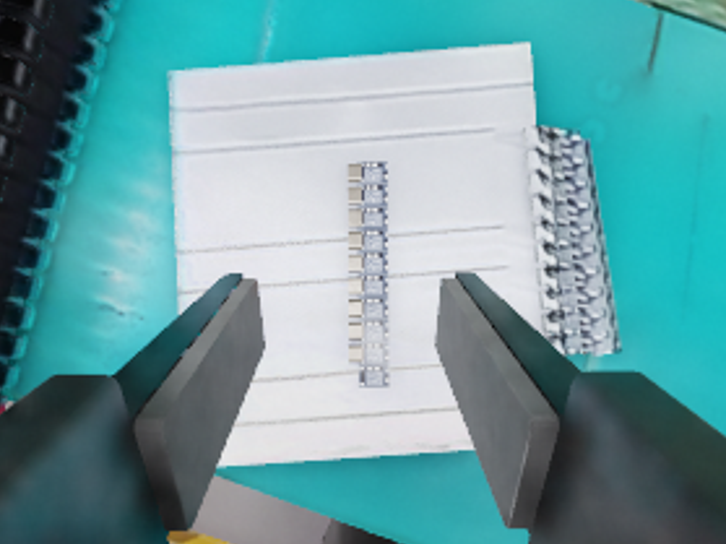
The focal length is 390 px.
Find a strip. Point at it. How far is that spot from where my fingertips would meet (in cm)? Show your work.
Where the fingertips would meet: at (349, 313), depth ≈ 8.9 cm
Strip: at (589, 329), depth ≈ 19.5 cm
Ahead = object depth - fingertip depth = 19.5 - 8.9 = 10.6 cm
Right of the fingertips ≈ 11.8 cm
Down from the fingertips ≈ 0.5 cm
Distance = √(ahead² + right² + down²) = √(10.6² + 11.8² + 0.5²) = 15.9 cm
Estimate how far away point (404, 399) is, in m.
0.19
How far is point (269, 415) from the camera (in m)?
0.19
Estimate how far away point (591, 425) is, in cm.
3.6
